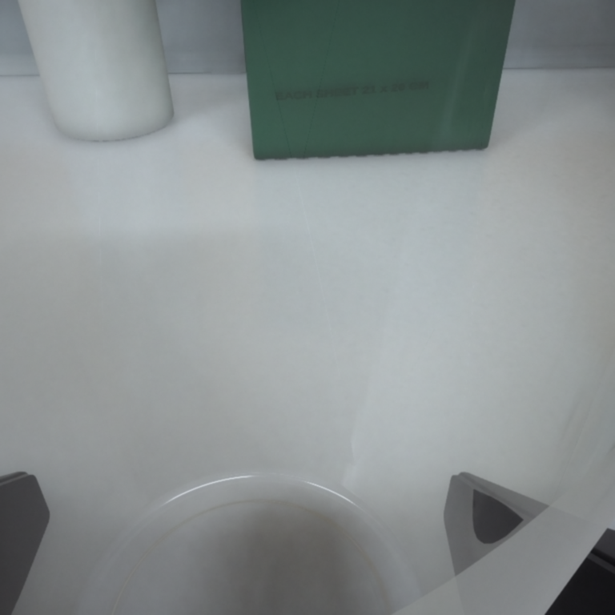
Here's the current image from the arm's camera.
Find the real distance, not the image one, between point (512, 512) and point (490, 508). [centimeters] Digits only.
0.8
please estimate depth for point (600, 611)
[centimeters] Digits only.
5.3
For this image, determine the depth of point (575, 606). [centimeters] Digits only.
5.8
What's the camera depth reading for point (490, 508) in centimeters? Digits only.
8.0
